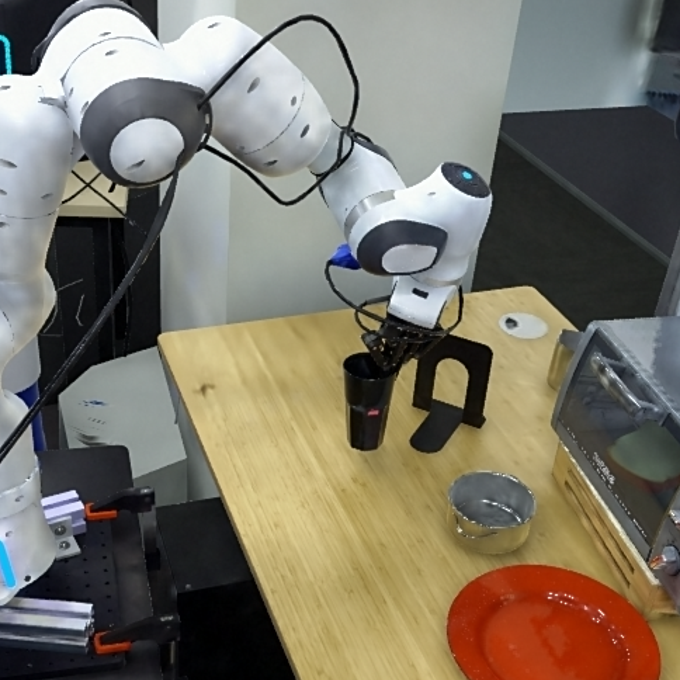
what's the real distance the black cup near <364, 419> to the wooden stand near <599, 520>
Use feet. 1.2
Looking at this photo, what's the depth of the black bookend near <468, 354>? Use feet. 5.3
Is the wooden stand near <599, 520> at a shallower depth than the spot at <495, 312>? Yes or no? yes
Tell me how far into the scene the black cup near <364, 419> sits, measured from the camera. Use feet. 4.9
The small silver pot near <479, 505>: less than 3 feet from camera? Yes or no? no
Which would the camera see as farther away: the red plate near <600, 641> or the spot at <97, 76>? red plate near <600, 641>
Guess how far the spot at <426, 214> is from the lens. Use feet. 4.1
